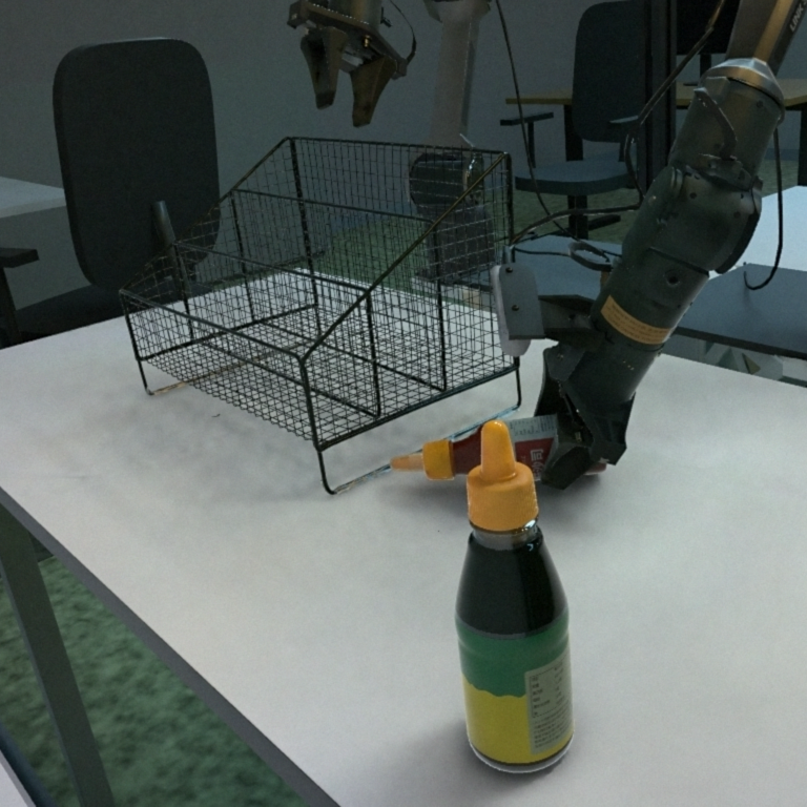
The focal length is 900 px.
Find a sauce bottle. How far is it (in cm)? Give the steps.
Pixel: (520, 578)
Endpoints: (458, 648), (570, 640)
Span in pixels = √((570 − 458)² + (648 − 640)²) = 112 px
True span ≈ 5.4 cm
Distance = focal length × true span / span in pixels = 900 × 5.4 / 112 = 43.4 cm
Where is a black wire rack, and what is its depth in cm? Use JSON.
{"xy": [318, 447], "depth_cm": 70.8}
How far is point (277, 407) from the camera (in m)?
0.914
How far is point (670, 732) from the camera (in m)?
0.463
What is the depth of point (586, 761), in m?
0.451
